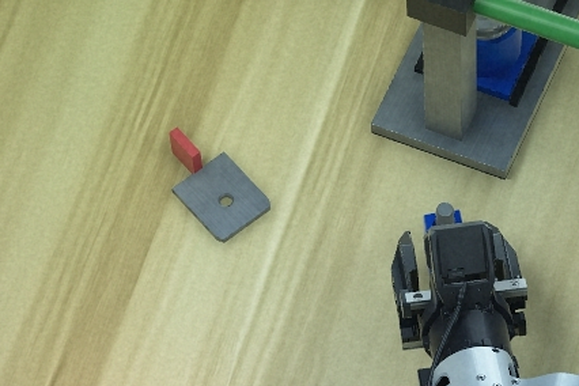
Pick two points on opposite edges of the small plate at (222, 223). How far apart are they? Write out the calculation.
Physical size ≈ 7.9 cm
Edges: (170, 141), (248, 225)
Apparent size = √((248 - 170)² + (225 - 141)²) = 115 px
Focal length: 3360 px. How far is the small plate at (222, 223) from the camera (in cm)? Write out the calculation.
Distance from the camera = focal length · physical size / apparent size = 3360 · 7.9 / 115 = 230.8 cm
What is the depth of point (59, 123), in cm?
223.8
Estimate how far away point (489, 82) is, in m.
2.225
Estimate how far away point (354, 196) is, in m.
2.208
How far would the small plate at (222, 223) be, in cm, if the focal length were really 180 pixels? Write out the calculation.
Distance from the camera = focal length · physical size / apparent size = 180 · 7.9 / 115 = 12.4 cm
